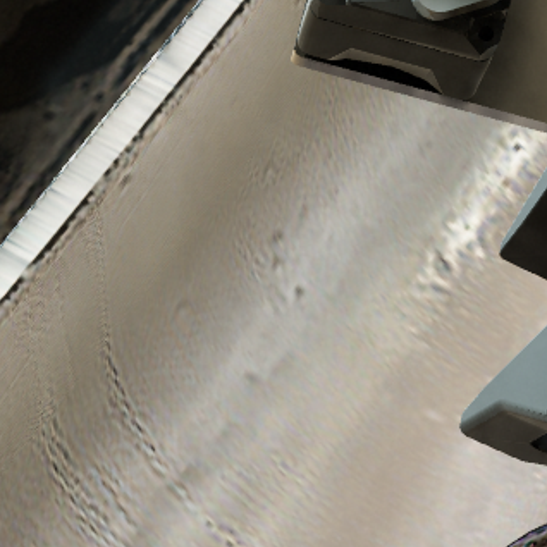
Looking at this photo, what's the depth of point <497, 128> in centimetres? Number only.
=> 87
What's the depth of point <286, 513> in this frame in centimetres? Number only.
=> 82
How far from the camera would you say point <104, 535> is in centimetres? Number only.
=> 79
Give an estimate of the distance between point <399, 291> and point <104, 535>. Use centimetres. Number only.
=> 10
